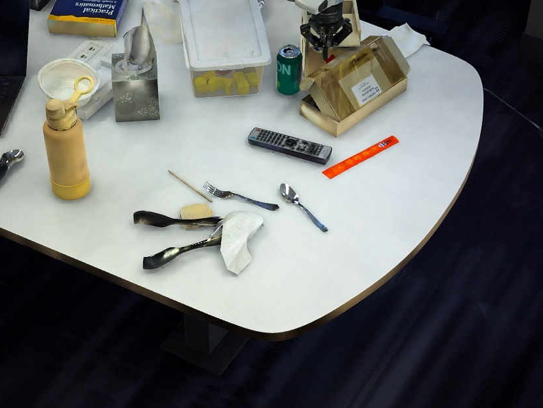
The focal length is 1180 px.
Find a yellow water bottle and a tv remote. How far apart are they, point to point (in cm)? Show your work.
Yellow water bottle: at (62, 167), depth ≈ 265.4 cm
Tv remote: at (307, 150), depth ≈ 279.3 cm
Offset across the image ≈ 56.4 cm
Depth offset = 279.3 - 265.4 = 13.9 cm
Straight-line distance = √(offset across the image² + depth offset²) = √(56.4² + 13.9²) = 58.1 cm
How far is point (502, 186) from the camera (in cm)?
380.5
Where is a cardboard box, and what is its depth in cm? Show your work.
Position in the image: (356, 69)
Edges: (304, 118), (401, 53)
Apparent size = √((401 - 304)² + (118 - 53)²) = 117 px
Real size ≈ 30.2 cm
Distance from the camera = focal length × real size / apparent size = 1180 × 30.2 / 117 = 304.6 cm
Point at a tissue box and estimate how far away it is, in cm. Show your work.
Position in the image: (137, 101)
Edges: (111, 74), (157, 71)
Apparent size = √((157 - 111)² + (74 - 71)²) = 46 px
Real size ≈ 11.0 cm
Distance from the camera = focal length × real size / apparent size = 1180 × 11.0 / 46 = 282.2 cm
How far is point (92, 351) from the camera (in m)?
3.37
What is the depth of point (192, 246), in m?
2.58
